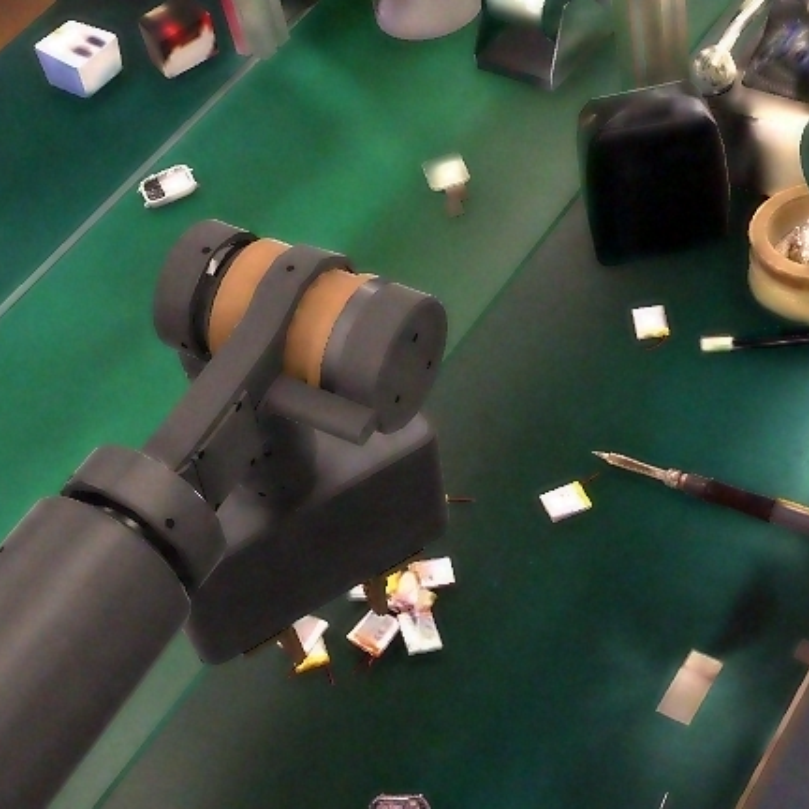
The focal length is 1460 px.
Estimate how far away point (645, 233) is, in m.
1.052
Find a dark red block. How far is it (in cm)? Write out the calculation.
Position in the image: (184, 23)
Edge pixels: (148, 52), (209, 18)
Span in the image = √((209 − 148)² + (52 − 18)²) = 70 px
Real span ≈ 6.8 cm
Distance from the camera = focal length × real span ÷ span in the image = 1460 × 6.8 ÷ 70 = 141.8 cm
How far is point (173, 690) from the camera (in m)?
0.919
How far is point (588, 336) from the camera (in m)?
1.037
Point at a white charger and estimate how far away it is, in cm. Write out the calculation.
Position in the image: (92, 53)
Edge pixels: (49, 82), (110, 31)
Span in the image = √((110 − 49)² + (82 − 31)²) = 80 px
Real span ≈ 7.7 cm
Distance from the camera = focal length × real span ÷ span in the image = 1460 × 7.7 ÷ 80 = 140.5 cm
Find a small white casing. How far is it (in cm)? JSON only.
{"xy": [169, 186], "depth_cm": 124.8}
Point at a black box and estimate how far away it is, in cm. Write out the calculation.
Position in the image: (641, 180)
Edge pixels: (580, 187), (724, 157)
Span in the image = √((724 − 580)² + (187 − 157)²) = 147 px
Real span ≈ 10.0 cm
Distance from the camera = focal length × real span ÷ span in the image = 1460 × 10.0 ÷ 147 = 99.3 cm
